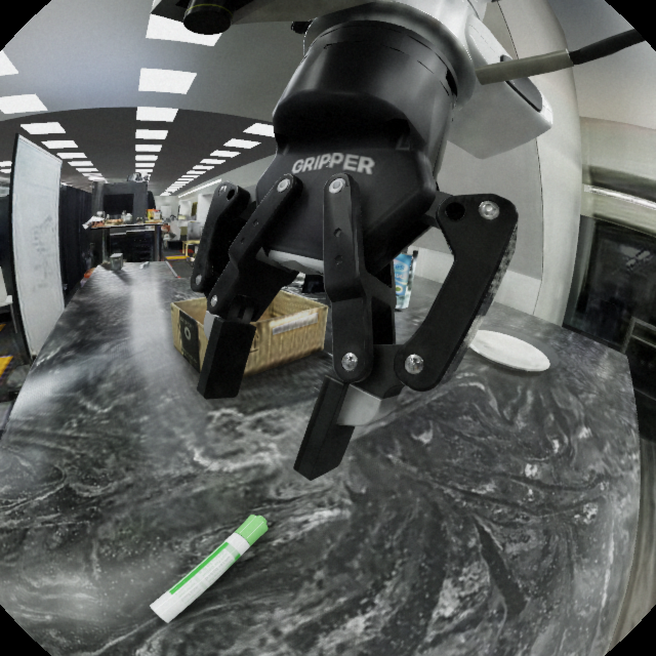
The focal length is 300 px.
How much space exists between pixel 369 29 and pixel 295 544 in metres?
0.32

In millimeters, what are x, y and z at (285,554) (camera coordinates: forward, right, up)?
(184, -33, -178)

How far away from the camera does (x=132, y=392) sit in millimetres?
343

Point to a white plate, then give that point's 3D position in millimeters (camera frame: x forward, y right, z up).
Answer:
(501,349), at (660, 441, -53)

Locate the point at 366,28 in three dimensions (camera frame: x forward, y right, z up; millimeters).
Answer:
(70, 15, 114)

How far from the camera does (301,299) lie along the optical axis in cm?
56.2

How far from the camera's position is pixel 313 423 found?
92mm

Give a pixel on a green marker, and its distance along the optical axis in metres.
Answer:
[211, 566], 0.148 metres

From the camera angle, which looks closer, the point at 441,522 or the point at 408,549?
the point at 408,549

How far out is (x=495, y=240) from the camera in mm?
66

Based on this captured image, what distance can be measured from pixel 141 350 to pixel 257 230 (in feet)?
1.54

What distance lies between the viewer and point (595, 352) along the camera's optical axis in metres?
0.74

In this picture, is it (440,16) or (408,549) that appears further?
(408,549)

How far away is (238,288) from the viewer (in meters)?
0.12

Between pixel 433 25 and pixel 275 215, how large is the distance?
10.4 centimetres

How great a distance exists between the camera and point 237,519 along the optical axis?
8.19 inches

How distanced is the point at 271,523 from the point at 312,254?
0.738ft

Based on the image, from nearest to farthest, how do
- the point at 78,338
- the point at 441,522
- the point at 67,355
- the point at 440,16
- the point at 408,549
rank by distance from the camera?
the point at 440,16 → the point at 408,549 → the point at 441,522 → the point at 67,355 → the point at 78,338

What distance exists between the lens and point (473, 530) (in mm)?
208
